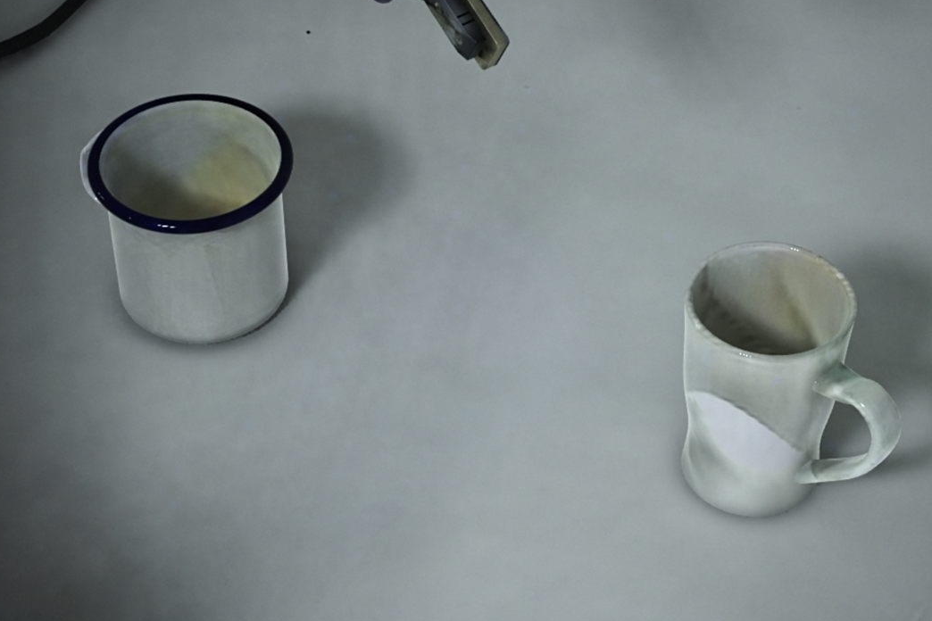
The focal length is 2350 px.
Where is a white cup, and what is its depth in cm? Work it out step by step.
Position in the image: (202, 156)
Endpoints: (165, 97), (243, 334)
Apparent span = √((243 − 165)² + (334 − 97)²) = 250 px
Real span ≈ 11.5 cm
Depth = focal length × real span / apparent span = 2350 × 11.5 / 250 = 108.1 cm
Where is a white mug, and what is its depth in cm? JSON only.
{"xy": [752, 373], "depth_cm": 95.7}
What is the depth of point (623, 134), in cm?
120.9
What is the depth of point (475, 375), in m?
1.081
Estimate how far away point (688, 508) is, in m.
1.027
